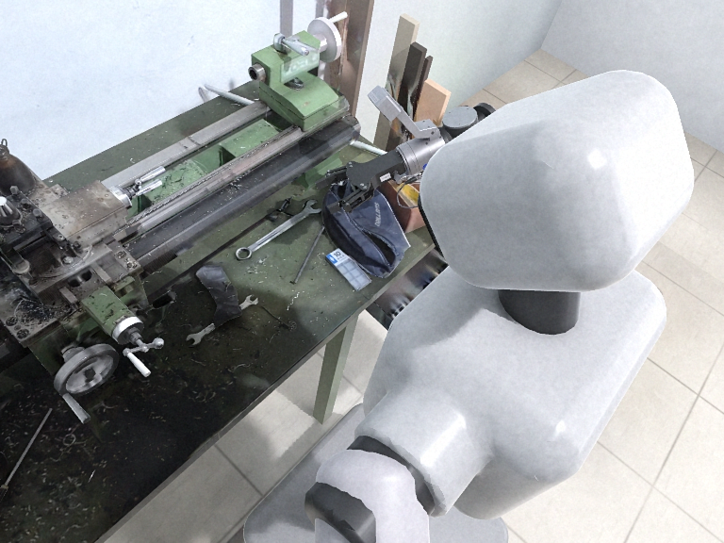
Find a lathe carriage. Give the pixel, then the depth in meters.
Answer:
(69, 235), 0.702 meters

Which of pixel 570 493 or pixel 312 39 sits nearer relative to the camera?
pixel 312 39

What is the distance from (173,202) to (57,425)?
0.39 m

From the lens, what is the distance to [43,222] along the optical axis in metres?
0.66

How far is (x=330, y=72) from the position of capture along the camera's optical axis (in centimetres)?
159.6

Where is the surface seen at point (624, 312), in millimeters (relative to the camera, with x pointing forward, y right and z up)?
(486, 240, -38)

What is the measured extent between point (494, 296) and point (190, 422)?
576 millimetres

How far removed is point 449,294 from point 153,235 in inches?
22.23

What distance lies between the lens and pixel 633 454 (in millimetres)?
1765

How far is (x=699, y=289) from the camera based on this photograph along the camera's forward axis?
2.23m

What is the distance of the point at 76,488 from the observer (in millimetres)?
764

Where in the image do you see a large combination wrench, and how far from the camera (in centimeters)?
(289, 222), 109.3 centimeters

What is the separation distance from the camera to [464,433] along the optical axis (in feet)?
1.39

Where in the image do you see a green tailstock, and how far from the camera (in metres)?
[304, 93], 1.000 metres

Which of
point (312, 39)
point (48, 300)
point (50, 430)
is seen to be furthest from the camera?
point (312, 39)

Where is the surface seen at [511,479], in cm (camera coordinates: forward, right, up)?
(43.9, 12.3, -17.2)

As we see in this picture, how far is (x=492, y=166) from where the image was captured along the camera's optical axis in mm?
331

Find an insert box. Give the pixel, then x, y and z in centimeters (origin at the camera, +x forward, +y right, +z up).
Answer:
[348,270], at (104.2, -2.7, 0.3)

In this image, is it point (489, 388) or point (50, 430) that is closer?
point (489, 388)

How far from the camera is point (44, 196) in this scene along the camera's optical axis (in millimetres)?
784

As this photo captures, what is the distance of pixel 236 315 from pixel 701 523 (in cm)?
164.1
